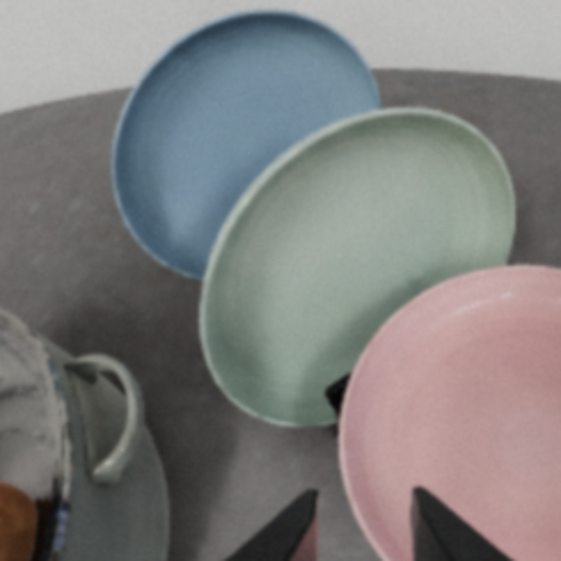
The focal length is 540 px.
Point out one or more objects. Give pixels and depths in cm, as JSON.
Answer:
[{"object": "cooking pot", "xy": [101, 502], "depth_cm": 24.9}]

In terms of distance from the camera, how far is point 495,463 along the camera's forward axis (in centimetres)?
23.9

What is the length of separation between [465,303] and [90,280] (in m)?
0.338

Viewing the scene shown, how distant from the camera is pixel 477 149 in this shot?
0.270 m

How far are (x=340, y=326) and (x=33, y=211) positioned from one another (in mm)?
411

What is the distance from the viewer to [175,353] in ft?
1.356

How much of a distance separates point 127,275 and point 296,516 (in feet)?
1.316

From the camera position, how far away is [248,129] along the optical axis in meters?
0.371

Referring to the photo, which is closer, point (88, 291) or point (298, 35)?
point (298, 35)

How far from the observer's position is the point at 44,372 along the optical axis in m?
0.258

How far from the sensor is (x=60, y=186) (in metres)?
0.571

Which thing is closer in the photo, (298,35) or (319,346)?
(319,346)

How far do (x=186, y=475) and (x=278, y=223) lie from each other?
0.199 metres

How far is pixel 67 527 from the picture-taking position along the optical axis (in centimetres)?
21.9

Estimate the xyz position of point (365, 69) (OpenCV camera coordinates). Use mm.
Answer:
(55, -150, 357)

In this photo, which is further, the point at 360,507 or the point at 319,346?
the point at 319,346

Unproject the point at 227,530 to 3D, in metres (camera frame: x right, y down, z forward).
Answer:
(-0.039, 0.164, 0.328)

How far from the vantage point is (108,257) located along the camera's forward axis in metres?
0.489
